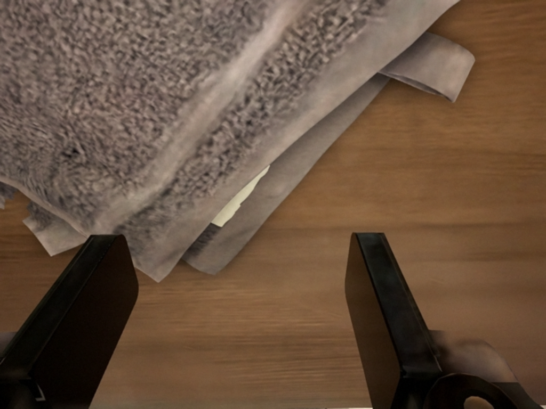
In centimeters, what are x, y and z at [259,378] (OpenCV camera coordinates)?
(-0.9, 12.0, 23.8)

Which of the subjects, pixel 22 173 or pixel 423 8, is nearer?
pixel 423 8

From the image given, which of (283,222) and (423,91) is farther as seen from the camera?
(283,222)

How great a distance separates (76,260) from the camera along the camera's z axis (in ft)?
0.247

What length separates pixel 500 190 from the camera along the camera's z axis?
0.159 meters

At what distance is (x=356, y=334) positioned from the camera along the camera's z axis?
0.081 m

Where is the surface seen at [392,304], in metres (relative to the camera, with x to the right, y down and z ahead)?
(0.022, 0.018, 0.064)

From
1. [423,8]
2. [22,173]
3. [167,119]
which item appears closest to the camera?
[423,8]

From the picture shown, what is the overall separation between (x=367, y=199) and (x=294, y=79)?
0.074m

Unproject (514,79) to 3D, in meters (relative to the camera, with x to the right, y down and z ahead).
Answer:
(0.094, -0.048, 0.133)

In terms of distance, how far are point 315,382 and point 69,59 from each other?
0.234 metres

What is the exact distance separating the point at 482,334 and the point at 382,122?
157mm

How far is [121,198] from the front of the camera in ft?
0.463

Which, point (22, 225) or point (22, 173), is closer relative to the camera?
point (22, 173)

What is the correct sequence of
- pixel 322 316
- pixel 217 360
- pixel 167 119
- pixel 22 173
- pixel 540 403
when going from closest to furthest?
pixel 167 119, pixel 22 173, pixel 322 316, pixel 217 360, pixel 540 403

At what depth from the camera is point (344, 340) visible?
0.216m

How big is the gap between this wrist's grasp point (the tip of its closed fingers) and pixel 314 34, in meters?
0.070

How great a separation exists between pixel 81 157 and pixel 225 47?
0.240ft

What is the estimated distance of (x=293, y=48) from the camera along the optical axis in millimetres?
109

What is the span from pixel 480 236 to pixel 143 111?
0.543ft

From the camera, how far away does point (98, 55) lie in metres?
0.110

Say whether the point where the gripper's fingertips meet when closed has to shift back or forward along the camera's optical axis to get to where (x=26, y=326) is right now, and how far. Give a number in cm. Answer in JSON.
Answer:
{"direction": "back", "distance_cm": 3.2}

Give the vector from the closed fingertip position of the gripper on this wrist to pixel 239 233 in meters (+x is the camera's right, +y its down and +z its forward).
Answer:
(-0.008, 0.001, 0.076)

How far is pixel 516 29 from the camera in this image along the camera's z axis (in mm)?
124

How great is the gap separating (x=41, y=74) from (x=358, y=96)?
11.2cm

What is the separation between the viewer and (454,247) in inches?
6.96

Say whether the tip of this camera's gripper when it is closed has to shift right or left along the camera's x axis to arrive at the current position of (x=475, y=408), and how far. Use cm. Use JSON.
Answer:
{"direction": "right", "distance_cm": 3.5}
